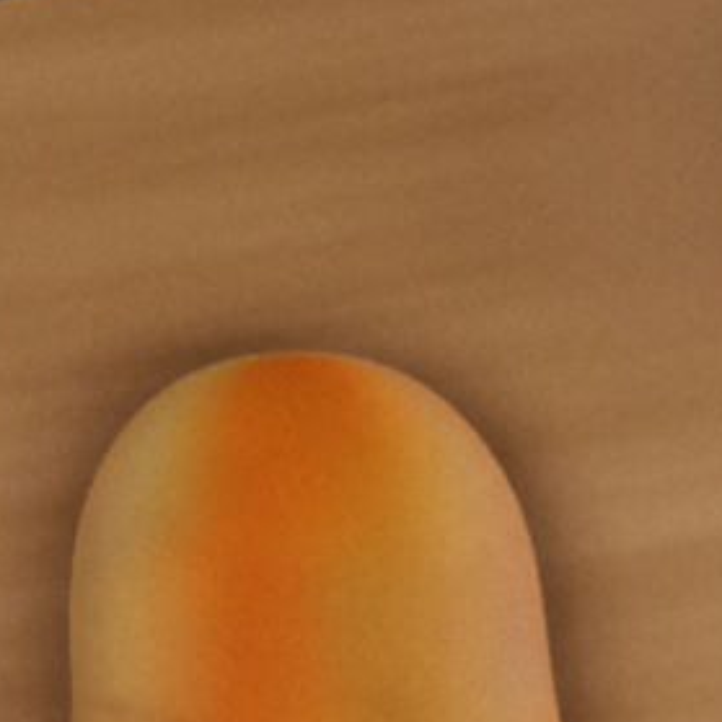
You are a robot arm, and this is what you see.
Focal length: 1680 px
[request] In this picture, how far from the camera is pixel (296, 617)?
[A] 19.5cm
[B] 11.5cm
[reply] [B] 11.5cm
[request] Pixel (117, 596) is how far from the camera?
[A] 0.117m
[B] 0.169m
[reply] [A] 0.117m
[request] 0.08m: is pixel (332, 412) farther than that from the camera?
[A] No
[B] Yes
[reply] [B] Yes
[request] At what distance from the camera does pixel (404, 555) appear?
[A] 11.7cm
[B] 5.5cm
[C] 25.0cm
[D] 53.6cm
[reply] [A] 11.7cm
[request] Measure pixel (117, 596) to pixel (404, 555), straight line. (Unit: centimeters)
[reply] 2.0cm.
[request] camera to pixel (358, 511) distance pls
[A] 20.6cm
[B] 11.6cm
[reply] [B] 11.6cm
